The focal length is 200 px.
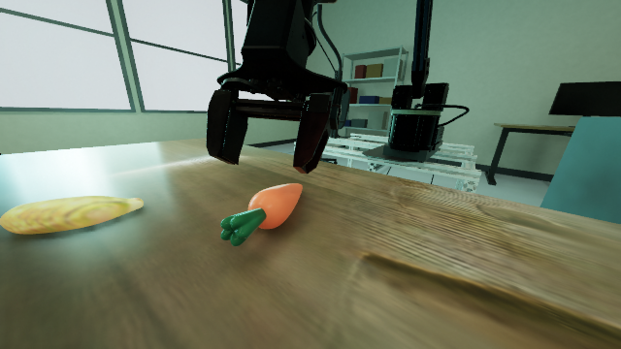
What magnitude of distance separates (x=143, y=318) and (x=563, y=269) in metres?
0.23

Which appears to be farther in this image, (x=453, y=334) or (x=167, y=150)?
(x=167, y=150)

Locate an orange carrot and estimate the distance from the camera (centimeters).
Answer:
(276, 207), 13.9 centimeters

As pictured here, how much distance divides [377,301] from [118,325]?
11.5 cm

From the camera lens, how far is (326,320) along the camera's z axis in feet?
0.29

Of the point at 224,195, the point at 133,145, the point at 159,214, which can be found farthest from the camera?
the point at 133,145

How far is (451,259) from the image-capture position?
128 mm

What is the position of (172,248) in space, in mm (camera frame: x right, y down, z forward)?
(-90, 48, 128)

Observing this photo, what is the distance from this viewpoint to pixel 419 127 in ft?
1.26

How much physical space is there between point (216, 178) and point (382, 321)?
235 millimetres

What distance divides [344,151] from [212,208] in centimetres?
38.7

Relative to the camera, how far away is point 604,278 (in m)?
0.12

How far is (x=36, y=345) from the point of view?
7.5 cm

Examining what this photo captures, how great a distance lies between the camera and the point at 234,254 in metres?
0.12

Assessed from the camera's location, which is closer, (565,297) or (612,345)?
(612,345)

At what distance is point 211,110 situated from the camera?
0.452ft

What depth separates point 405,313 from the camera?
92mm

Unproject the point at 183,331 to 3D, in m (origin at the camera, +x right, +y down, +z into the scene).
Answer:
(-0.052, 0.065, 0.082)

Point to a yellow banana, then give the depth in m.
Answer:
(22, 218), 0.127 m
